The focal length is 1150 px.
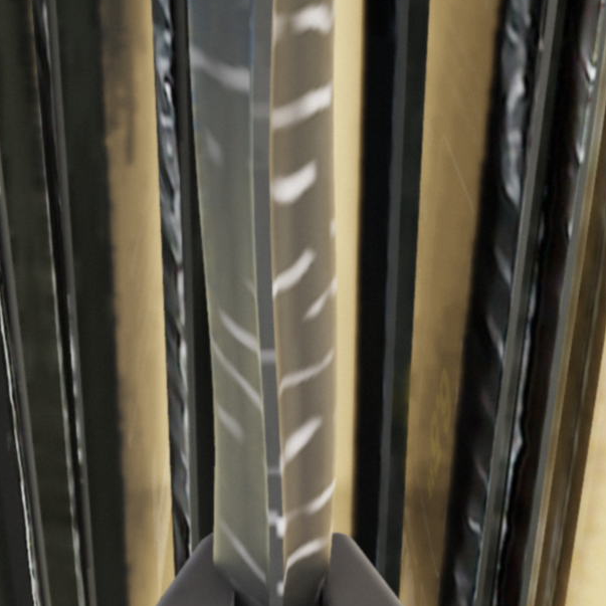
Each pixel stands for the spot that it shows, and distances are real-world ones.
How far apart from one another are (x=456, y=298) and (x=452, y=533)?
34 mm

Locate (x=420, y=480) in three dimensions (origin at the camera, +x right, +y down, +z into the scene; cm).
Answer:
(1.9, 2.9, 19.2)

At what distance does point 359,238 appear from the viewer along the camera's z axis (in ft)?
0.469

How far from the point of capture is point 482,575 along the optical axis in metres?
0.161

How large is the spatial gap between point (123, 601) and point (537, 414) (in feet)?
0.220

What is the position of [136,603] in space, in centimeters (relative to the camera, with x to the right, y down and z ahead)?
(-2.6, 4.8, 18.4)

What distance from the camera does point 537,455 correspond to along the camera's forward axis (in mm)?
152

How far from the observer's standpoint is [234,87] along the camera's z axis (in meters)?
0.070

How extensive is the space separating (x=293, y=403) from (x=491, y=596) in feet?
0.328

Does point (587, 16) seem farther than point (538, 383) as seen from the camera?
No

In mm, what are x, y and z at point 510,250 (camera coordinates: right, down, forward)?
(25, -6, 138)

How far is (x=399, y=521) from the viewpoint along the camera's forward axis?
163 mm

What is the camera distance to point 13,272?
5.33 inches

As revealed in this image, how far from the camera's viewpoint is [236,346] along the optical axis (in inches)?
3.16

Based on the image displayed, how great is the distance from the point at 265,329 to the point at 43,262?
0.239 ft

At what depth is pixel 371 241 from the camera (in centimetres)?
14.0

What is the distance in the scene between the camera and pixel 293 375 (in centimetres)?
8.0

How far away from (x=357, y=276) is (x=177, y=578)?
6.0 cm

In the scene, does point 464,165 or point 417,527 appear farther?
point 417,527

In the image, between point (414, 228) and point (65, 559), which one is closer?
point (414, 228)

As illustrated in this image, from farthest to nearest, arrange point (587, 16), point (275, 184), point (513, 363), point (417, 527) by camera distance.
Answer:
point (417, 527) > point (513, 363) > point (587, 16) > point (275, 184)

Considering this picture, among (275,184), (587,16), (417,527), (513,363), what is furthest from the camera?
(417,527)
